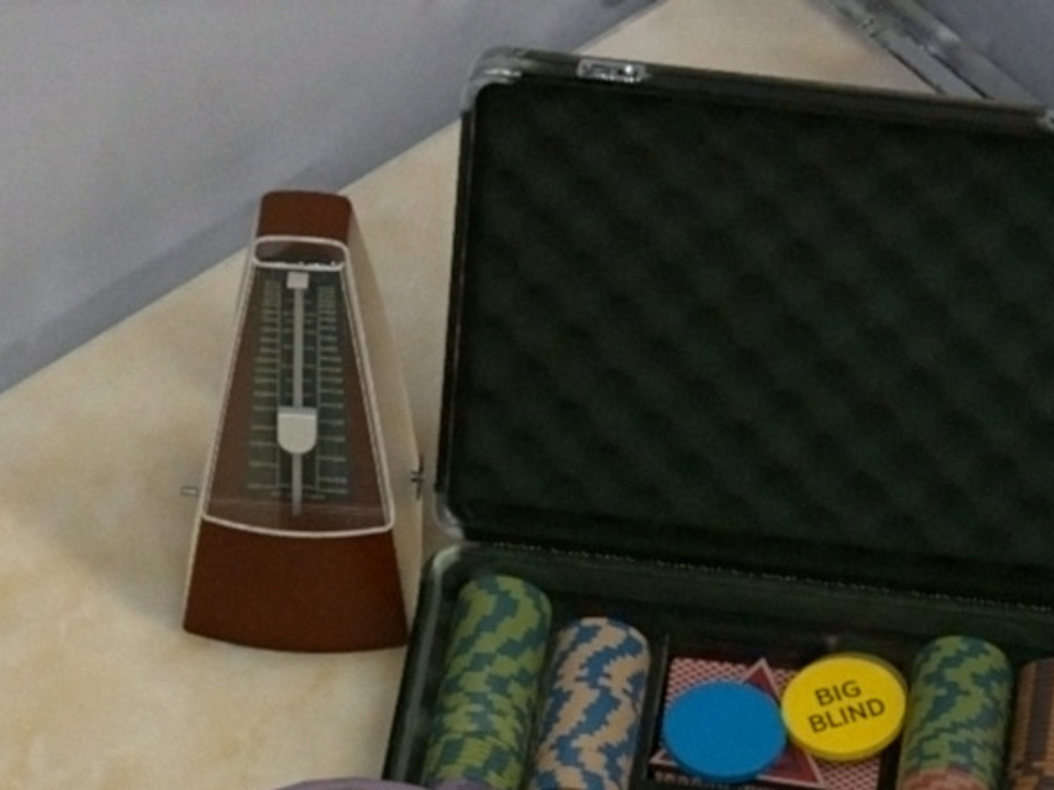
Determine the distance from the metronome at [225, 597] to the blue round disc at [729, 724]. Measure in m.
Approx. 0.21 m.
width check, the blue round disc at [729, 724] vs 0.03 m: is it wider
Yep.
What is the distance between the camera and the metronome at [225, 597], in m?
Approx. 2.86 m.
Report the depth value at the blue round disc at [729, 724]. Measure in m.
Approx. 2.81 m.
